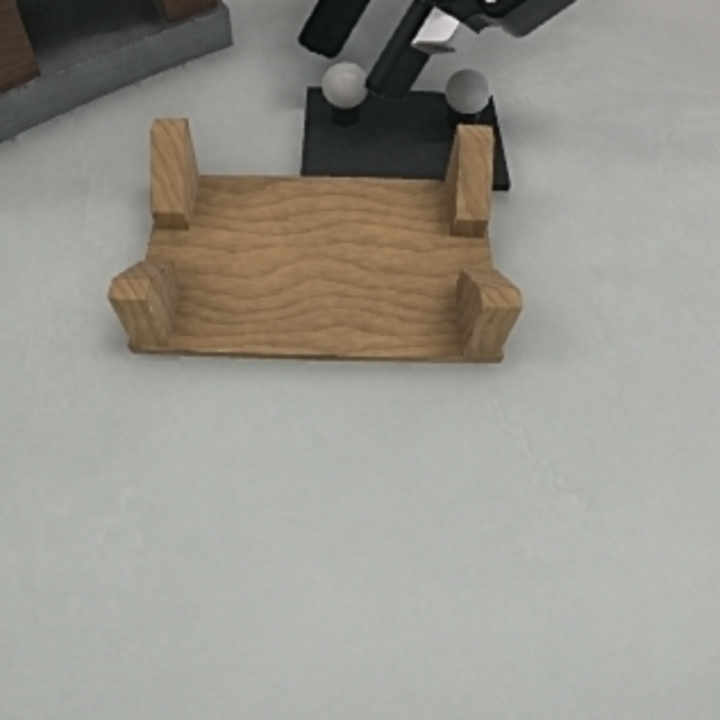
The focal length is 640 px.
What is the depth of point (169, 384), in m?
0.195
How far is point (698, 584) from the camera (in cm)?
16.2
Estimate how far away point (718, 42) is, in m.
0.313
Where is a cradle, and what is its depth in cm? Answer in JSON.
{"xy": [371, 205], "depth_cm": 22.8}
